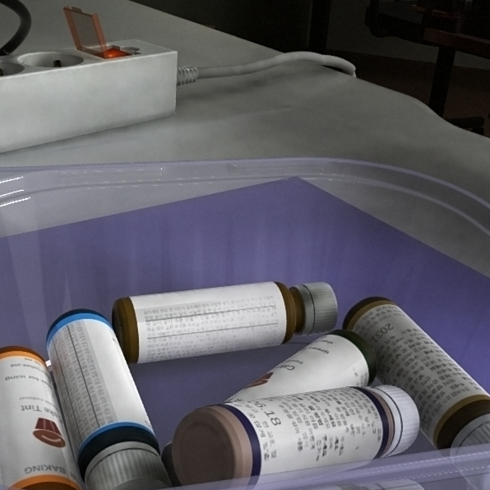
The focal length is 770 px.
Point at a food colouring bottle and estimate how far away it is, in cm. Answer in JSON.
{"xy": [94, 417], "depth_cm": 20.2}
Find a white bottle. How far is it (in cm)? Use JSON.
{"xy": [19, 409], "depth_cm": 20.2}
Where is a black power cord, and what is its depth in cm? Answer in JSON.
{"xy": [20, 31], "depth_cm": 44.9}
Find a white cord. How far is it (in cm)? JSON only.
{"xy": [251, 67], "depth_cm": 58.0}
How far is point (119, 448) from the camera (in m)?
0.192
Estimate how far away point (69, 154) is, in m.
0.450
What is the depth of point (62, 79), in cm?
45.4
